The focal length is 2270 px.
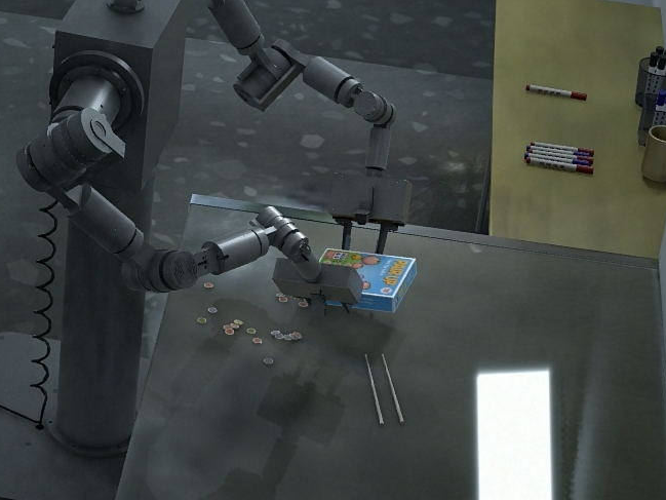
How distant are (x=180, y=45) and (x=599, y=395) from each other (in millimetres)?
1029

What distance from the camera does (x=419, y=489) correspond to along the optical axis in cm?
399.8

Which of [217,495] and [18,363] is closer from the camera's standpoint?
[217,495]

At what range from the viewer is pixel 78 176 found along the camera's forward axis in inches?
148.66

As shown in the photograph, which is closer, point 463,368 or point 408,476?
point 408,476

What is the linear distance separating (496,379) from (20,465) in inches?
37.01

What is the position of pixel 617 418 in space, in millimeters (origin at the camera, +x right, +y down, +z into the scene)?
(532, 315, 4249)

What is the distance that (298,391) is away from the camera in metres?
4.205

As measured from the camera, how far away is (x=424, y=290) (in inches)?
179.07

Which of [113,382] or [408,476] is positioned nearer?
[408,476]

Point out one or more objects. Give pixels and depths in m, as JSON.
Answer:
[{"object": "marker", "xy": [550, 162], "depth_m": 5.063}]

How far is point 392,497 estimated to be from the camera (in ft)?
13.025

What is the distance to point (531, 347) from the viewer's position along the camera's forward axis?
4.418 meters

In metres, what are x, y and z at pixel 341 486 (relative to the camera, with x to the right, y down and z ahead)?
(0.014, 0.414, 3.980)

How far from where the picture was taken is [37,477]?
4392 millimetres

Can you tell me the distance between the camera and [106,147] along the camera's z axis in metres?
3.744

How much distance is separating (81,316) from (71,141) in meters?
0.676

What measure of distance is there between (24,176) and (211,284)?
0.774 metres
